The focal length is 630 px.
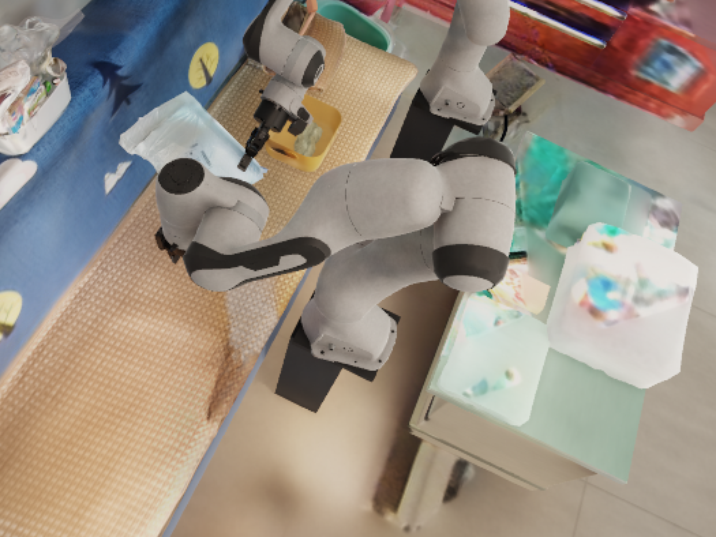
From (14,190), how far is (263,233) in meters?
0.642

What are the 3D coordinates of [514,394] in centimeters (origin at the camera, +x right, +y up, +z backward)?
(38.7, -31.2, -154.6)

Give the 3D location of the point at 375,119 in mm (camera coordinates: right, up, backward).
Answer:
(55, 461, -1939)

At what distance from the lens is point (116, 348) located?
1.490 m

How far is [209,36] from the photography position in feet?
5.532

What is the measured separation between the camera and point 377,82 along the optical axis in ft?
6.547

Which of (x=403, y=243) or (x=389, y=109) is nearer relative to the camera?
(x=403, y=243)

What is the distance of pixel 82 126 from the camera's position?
1.319 metres

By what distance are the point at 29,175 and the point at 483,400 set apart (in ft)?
3.658

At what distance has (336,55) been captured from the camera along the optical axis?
1909 millimetres

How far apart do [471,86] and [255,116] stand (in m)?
0.621

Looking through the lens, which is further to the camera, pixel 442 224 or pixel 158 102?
pixel 158 102

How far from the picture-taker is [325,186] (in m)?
0.863

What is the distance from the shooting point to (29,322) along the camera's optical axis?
1.400 m

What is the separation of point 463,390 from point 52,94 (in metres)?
1.101

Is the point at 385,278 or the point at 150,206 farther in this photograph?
the point at 150,206

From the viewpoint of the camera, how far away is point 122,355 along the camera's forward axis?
1.485 m
